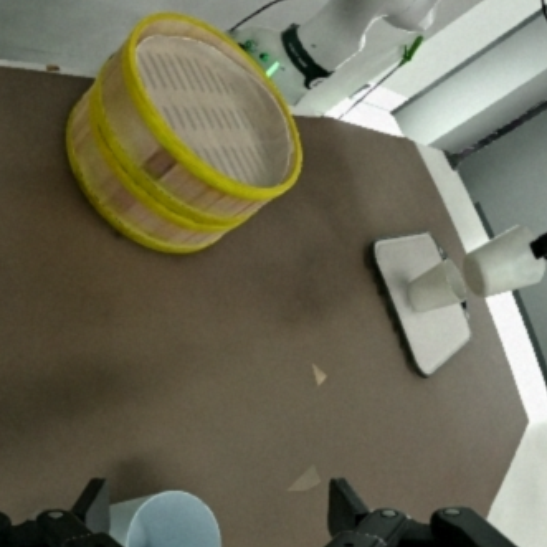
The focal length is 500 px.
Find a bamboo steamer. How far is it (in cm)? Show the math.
Location: (116, 108)
Edge pixels: (120, 46), (272, 198)
Size in the image = √((272 − 120)² + (198 − 46)²) = 215 px
True size ≈ 19.5 cm
Distance = focal length × true size / size in the image = 500 × 19.5 / 215 = 45.3 cm
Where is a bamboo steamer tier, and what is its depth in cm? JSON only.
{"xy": [103, 192], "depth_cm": 46.5}
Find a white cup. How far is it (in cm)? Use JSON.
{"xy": [489, 275], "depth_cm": 51.0}
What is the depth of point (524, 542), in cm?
79.3
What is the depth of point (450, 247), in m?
1.095
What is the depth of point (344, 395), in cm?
60.1
